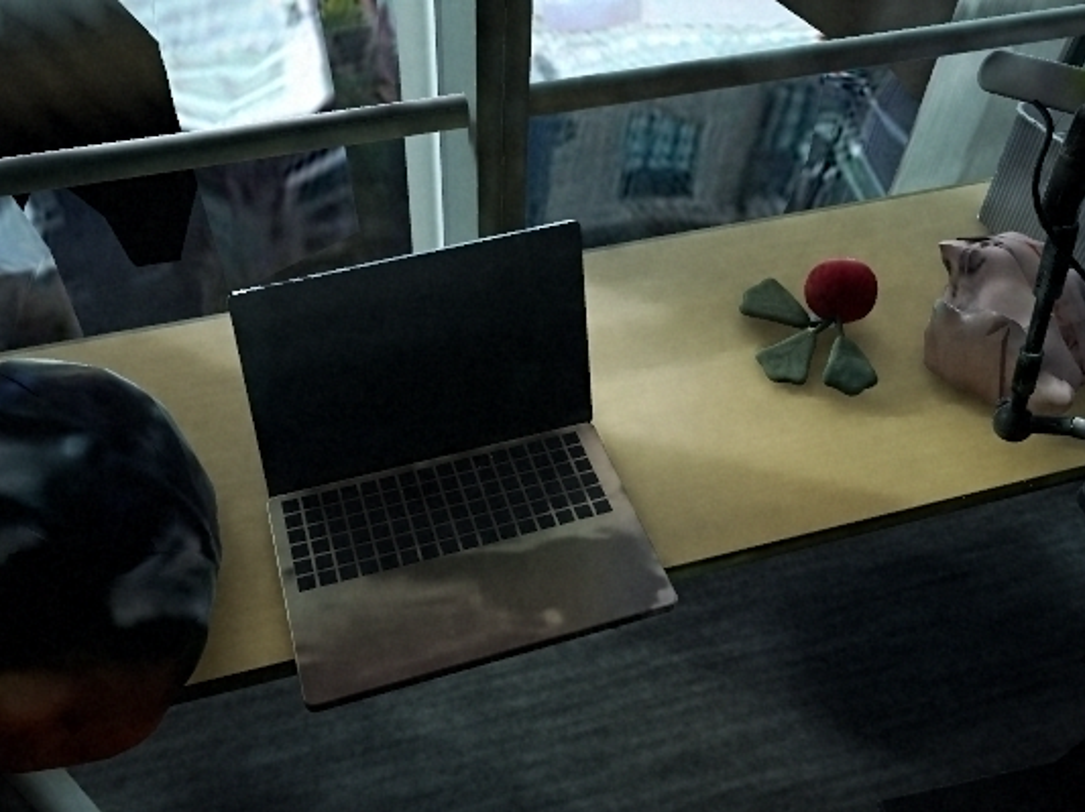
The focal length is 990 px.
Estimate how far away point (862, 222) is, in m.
1.26
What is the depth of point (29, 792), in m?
0.88
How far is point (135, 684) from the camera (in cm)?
76.6
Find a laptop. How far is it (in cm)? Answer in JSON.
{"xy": [379, 495], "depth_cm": 95.0}
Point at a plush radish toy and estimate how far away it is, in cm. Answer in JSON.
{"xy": [833, 290], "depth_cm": 107.6}
